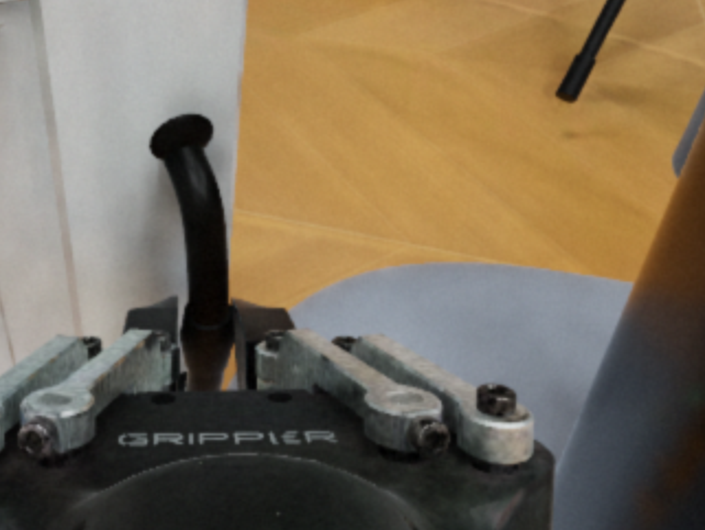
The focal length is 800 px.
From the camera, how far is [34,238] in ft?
0.636

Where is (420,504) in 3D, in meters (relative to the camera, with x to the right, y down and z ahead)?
(0.007, 0.031, 0.115)

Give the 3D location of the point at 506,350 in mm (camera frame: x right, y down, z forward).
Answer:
(101, 57, 620)

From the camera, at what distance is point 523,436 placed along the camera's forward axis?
12.3cm

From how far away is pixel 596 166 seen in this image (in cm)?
109.9

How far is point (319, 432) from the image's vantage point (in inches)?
5.28

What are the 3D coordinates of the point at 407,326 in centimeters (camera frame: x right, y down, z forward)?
(3.4, 4.2, 62.4)

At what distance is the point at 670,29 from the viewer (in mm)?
1347

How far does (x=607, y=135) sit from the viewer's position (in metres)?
1.145

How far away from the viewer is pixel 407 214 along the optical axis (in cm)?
99.3

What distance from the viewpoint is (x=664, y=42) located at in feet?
4.324

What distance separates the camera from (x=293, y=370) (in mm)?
156
